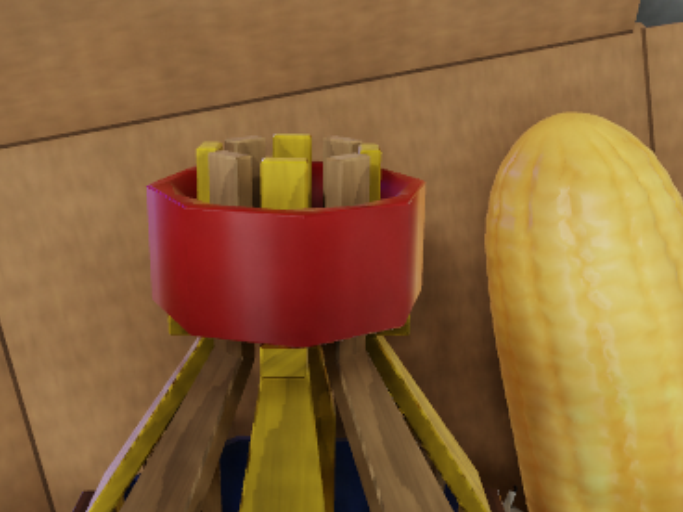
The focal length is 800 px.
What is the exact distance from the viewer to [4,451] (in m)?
0.142

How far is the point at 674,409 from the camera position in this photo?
0.413 ft

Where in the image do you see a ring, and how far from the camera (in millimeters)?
(379, 266), 90 millimeters

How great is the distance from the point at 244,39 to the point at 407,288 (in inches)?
2.32

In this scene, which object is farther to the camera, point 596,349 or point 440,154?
point 440,154

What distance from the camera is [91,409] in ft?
0.478

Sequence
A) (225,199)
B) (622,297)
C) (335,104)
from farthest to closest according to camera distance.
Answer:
1. (335,104)
2. (622,297)
3. (225,199)

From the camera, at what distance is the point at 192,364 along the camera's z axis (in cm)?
10.3

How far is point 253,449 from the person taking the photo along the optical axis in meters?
0.092

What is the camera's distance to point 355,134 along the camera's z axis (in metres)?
0.144

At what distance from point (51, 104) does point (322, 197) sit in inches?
2.00

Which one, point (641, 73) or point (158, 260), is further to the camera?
point (641, 73)

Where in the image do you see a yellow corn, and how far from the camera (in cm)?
(567, 251), 12.4 cm

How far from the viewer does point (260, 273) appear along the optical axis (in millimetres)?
86

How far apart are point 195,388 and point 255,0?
6.4cm

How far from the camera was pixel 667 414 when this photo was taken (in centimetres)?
12.6

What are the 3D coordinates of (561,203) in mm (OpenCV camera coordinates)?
(34, -8, 124)

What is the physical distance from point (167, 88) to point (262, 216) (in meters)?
0.058

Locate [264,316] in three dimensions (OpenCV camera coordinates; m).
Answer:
(-0.008, 0.007, 0.087)
